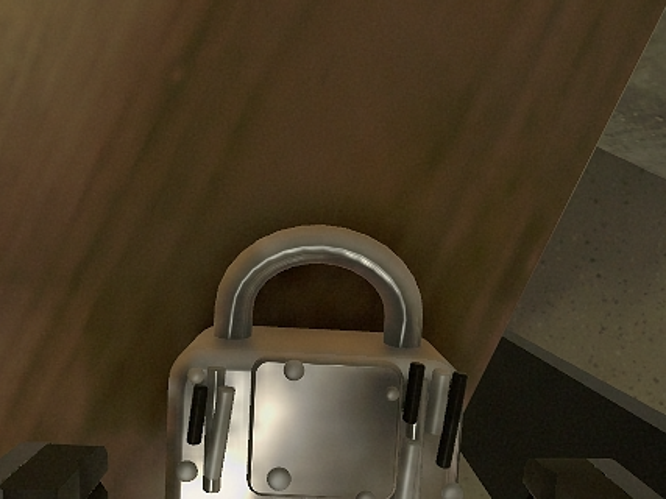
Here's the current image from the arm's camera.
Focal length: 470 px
Prompt: What is the depth value of pixel (265, 33)? Answer in a sentence.
Response: The image puts pixel (265, 33) at a depth of 0.095 metres.

Prompt: Give the depth of pixel (33, 311) relative to the camera. Answer in a sentence.
Response: The camera sees pixel (33, 311) at a depth of 0.096 metres.

Prompt: Distance of pixel (621, 423) from camera < 0.2 metres? Answer yes or no.
Response: no

Prompt: What is the distance between the camera and pixel (654, 53)? Answer in a sentence.
Response: From the lens, pixel (654, 53) is about 0.644 metres away.

Prompt: Which is the far one, pixel (361, 410) or pixel (381, 326)? Answer in a sentence.
Response: Comparing pixel (361, 410) with pixel (381, 326), the object at greater depth is pixel (381, 326).

Prompt: How far into the scene is pixel (326, 19), counting from the camera? Answer in a sentence.
Response: The scene depth at pixel (326, 19) is 0.096 metres.

